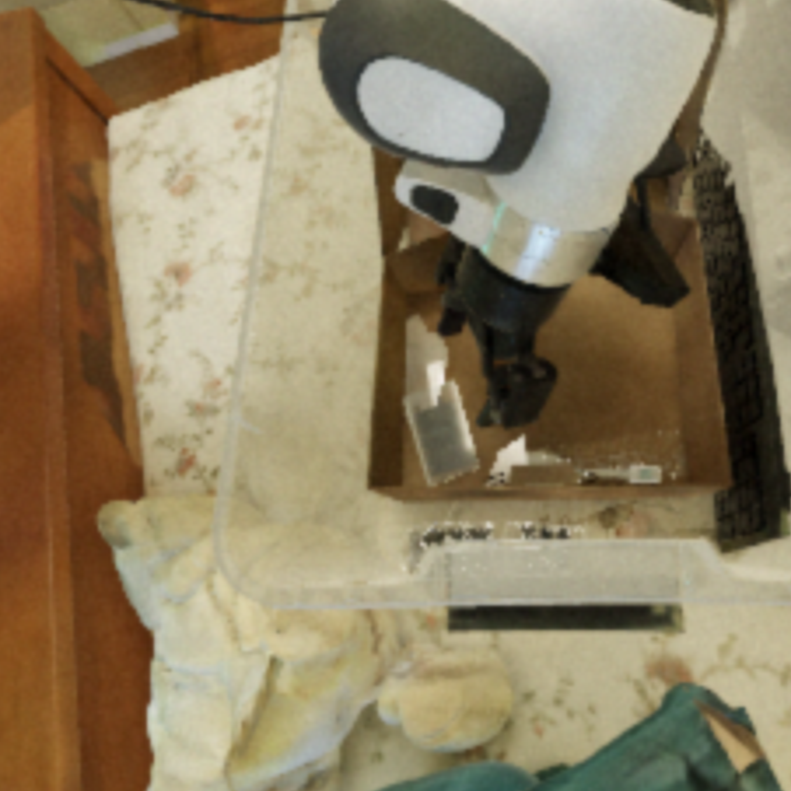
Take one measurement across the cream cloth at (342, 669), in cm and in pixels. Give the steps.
Physical size ≈ 26.4 cm
Opposite edges: (154, 697), (493, 648)
Size in pixels = √((493 - 154)² + (697 - 648)²) = 343 px
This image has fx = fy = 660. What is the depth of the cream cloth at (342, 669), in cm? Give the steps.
Distance = focal length · physical size / size in pixels = 660 · 26.4 / 343 = 50.8 cm
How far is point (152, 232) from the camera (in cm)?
78.5
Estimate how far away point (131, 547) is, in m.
0.57
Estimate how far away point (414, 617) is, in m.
0.58
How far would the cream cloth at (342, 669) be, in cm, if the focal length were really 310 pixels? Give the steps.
Distance = focal length · physical size / size in pixels = 310 · 26.4 / 343 = 23.9 cm
